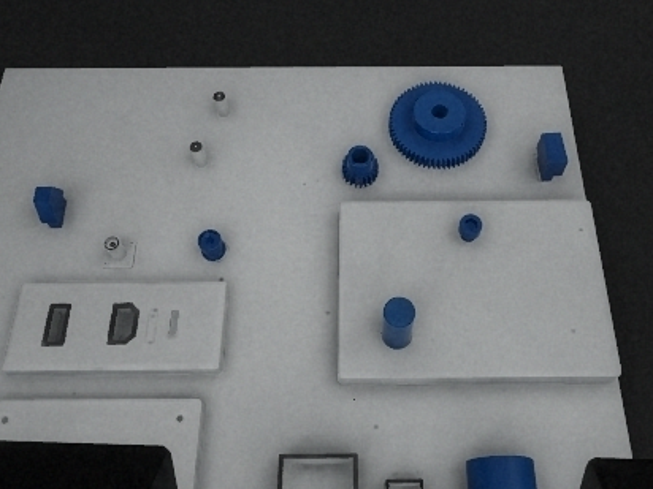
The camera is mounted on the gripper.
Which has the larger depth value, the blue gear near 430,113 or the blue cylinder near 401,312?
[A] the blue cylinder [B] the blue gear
[B] the blue gear
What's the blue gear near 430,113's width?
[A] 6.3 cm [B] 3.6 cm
[A] 6.3 cm
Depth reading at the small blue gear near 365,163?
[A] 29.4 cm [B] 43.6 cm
[B] 43.6 cm
